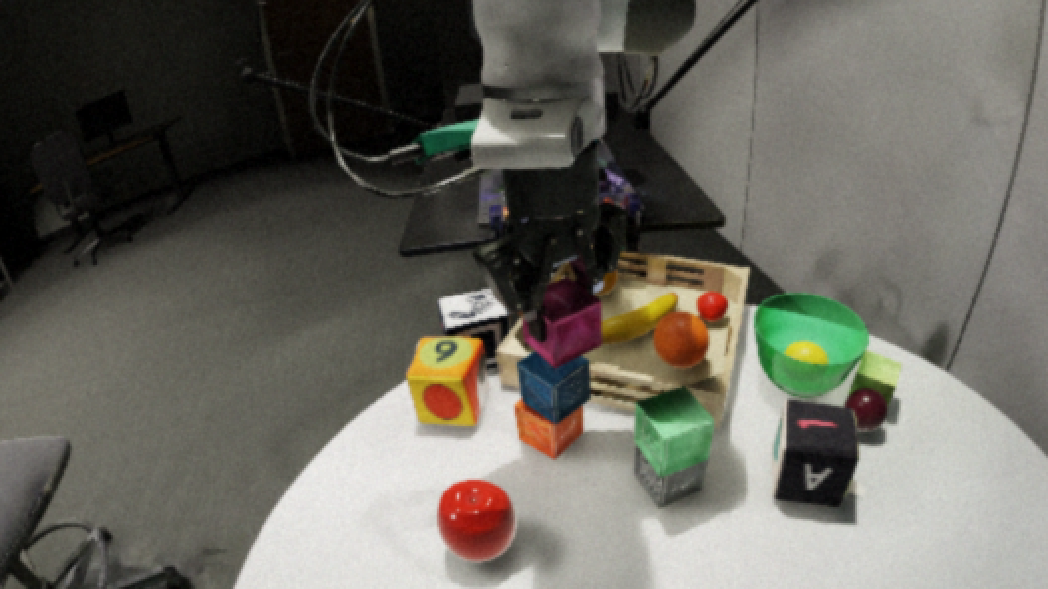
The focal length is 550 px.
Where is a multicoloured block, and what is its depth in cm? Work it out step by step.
Pixel: (436, 398)
Edges: (447, 338), (447, 423)
Size in the image = 423 − 338 = 85 px
Real size ≈ 10.2 cm
Distance = focal length × real size / size in the image = 550 × 10.2 / 85 = 66.0 cm
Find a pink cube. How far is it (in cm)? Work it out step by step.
Pixel: (573, 333)
Edges: (542, 356), (590, 294)
Size in the image = √((590 − 542)² + (356 − 294)²) = 78 px
Real size ≈ 7.0 cm
Distance = focal length × real size / size in the image = 550 × 7.0 / 78 = 49.4 cm
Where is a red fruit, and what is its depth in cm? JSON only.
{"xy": [470, 524], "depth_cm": 46.0}
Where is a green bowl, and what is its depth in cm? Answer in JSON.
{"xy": [792, 375], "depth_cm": 59.5}
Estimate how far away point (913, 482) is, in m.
0.52
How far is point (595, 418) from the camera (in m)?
0.65
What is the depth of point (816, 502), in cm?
50.9
